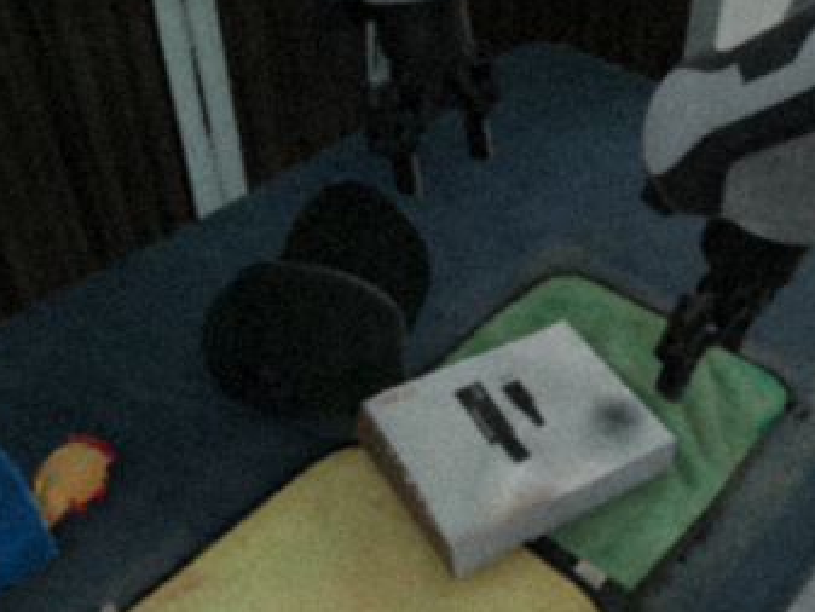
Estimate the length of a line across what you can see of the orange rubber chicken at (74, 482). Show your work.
True span ≈ 5.0 cm
Opposite edges: (49, 457), (94, 501)
Apparent span = √((94 − 49)² + (501 − 457)²) = 63 px
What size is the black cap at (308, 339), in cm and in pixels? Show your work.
True span ≈ 21.6 cm
Opposite edges: (241, 405), (419, 232)
Apparent span = √((419 − 241)² + (405 − 232)²) = 248 px
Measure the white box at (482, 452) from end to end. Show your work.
True span ≈ 20.7 cm
Opposite edges: (398, 498), (618, 379)
Apparent span = √((618 − 398)² + (498 − 379)²) = 250 px
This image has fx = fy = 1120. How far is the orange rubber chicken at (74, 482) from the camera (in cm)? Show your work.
Depth = focal length × true span / apparent span = 1120 × 5.0 / 63 = 88.9 cm
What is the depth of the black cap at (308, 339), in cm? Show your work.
Depth = focal length × true span / apparent span = 1120 × 21.6 / 248 = 97.5 cm
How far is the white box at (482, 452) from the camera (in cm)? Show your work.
Depth = focal length × true span / apparent span = 1120 × 20.7 / 250 = 92.7 cm
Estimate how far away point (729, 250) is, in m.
0.785
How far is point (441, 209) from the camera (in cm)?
121.4
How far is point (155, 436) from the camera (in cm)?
93.9
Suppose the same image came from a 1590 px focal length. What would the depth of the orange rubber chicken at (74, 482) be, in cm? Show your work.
Depth = focal length × true span / apparent span = 1590 × 5.0 / 63 = 126.2 cm
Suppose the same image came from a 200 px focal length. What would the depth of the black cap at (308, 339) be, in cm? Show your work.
Depth = focal length × true span / apparent span = 200 × 21.6 / 248 = 17.4 cm
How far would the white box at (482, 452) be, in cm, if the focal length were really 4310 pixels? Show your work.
Depth = focal length × true span / apparent span = 4310 × 20.7 / 250 = 356.9 cm
